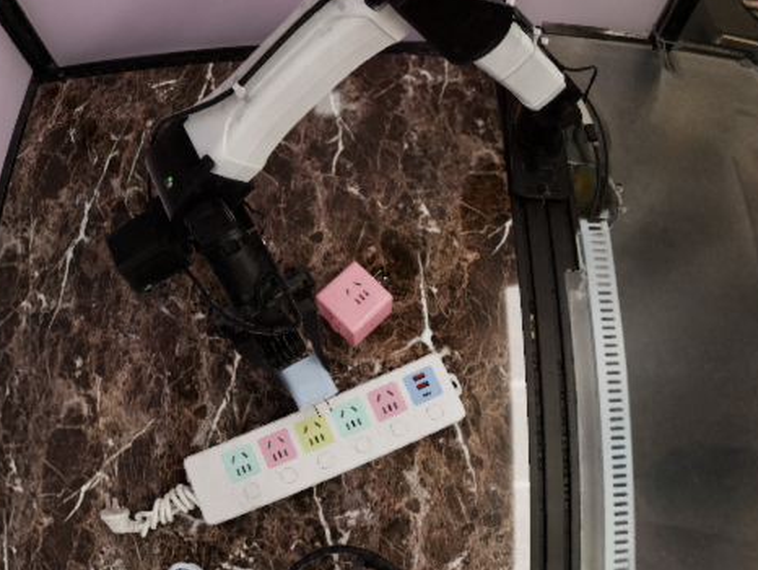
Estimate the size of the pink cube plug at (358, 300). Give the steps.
True size ≈ 6.9 cm
Edge pixels: (336, 276), (379, 322)
Apparent size = √((379 − 336)² + (322 − 276)²) = 63 px
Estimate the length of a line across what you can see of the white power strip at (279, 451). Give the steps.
True size ≈ 7.8 cm
Edge pixels: (268, 423), (297, 491)
Apparent size = √((297 − 268)² + (491 − 423)²) = 74 px
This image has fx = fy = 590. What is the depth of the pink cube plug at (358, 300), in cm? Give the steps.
Distance = focal length × true size / apparent size = 590 × 6.9 / 63 = 64.6 cm
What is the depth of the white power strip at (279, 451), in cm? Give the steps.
Distance = focal length × true size / apparent size = 590 × 7.8 / 74 = 62.2 cm
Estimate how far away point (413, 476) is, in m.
0.63
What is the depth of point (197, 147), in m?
0.43
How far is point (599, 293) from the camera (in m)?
0.67
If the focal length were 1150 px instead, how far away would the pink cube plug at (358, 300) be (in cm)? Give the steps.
Distance = focal length × true size / apparent size = 1150 × 6.9 / 63 = 126.0 cm
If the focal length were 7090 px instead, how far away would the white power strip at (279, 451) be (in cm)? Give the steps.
Distance = focal length × true size / apparent size = 7090 × 7.8 / 74 = 747.3 cm
